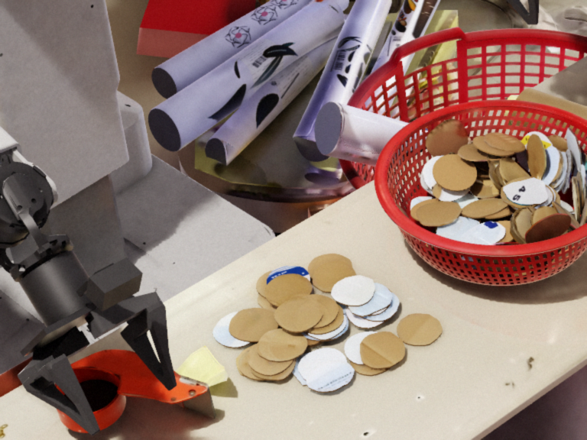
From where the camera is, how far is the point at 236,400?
62.59 inches

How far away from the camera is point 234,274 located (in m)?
1.747

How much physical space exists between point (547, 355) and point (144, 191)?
80.1cm

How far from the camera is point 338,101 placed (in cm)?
236.3

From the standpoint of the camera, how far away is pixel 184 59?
98.46 inches

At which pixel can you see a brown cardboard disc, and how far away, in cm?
[424,332], 164.2 cm

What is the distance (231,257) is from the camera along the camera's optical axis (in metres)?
2.061

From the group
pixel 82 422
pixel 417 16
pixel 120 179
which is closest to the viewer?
pixel 82 422

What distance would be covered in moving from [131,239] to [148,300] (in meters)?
0.782

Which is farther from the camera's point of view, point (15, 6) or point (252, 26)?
point (252, 26)

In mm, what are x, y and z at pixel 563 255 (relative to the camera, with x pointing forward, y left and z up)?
(1631, -303, -40)

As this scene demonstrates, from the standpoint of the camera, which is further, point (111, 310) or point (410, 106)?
point (410, 106)

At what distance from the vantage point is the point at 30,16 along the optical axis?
1712mm

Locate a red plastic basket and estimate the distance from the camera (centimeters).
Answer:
(394, 215), 165.6 centimeters

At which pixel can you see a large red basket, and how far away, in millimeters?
[367,85], 2187 millimeters

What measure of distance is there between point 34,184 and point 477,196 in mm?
649

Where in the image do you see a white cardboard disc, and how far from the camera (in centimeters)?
(331, 380), 159.1 centimeters

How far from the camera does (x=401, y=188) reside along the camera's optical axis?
1775mm

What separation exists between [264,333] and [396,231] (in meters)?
0.234

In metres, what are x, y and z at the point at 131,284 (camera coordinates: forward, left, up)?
(1.257, 0.140, -0.056)

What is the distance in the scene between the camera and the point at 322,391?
5.180 feet
